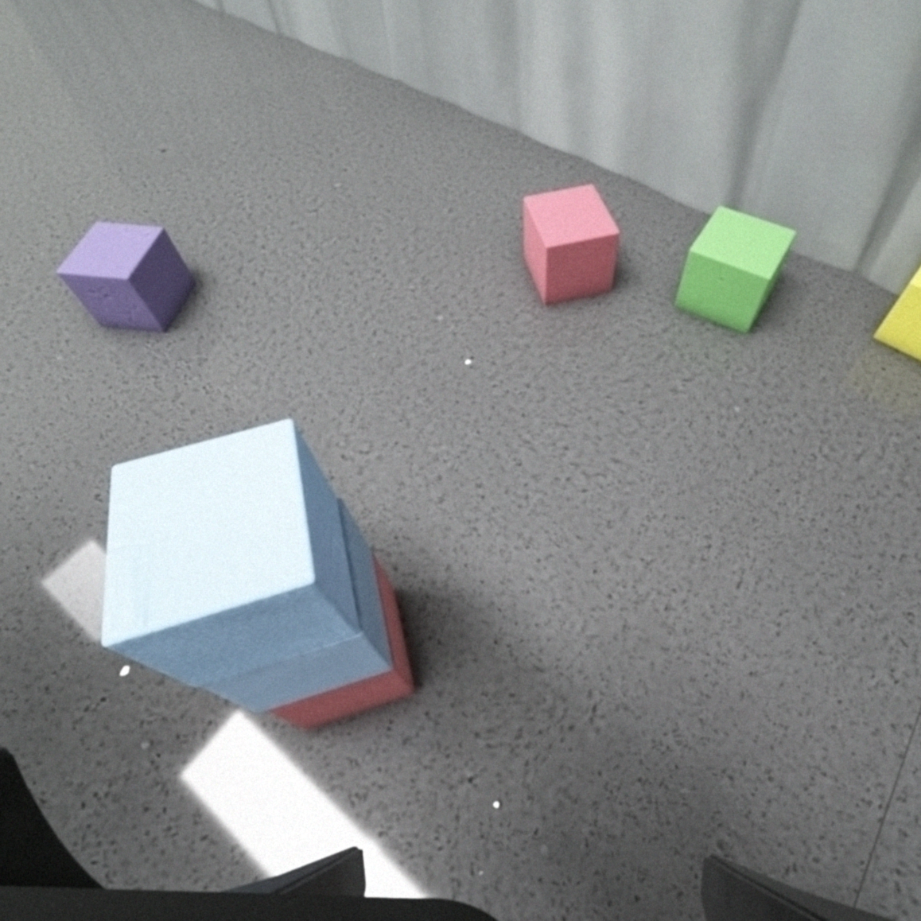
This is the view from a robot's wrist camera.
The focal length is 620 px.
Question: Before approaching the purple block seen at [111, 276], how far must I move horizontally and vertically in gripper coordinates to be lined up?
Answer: Left: 275 millimeters and up: 117 millimeters.

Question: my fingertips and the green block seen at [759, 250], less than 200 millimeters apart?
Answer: Nope.

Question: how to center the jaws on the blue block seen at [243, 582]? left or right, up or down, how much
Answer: Left: 78 millimeters and up: 44 millimeters.

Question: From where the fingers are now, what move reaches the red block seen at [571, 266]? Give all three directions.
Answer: Right: 27 millimeters, up: 123 millimeters and forward: 332 millimeters.

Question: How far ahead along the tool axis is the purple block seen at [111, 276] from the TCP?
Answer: 298 millimeters.

